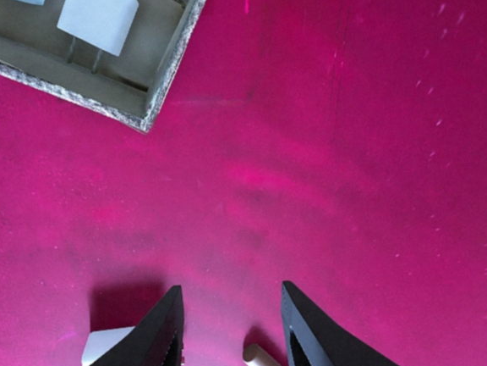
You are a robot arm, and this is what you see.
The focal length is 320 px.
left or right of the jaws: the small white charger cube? left
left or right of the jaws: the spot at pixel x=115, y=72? left
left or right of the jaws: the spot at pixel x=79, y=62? left
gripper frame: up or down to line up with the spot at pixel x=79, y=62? up
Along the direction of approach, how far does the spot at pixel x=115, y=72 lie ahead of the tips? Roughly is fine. 9 cm
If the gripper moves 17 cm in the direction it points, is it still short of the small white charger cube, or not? no
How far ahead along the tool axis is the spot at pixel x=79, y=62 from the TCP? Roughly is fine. 9 cm
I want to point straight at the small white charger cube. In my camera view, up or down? up
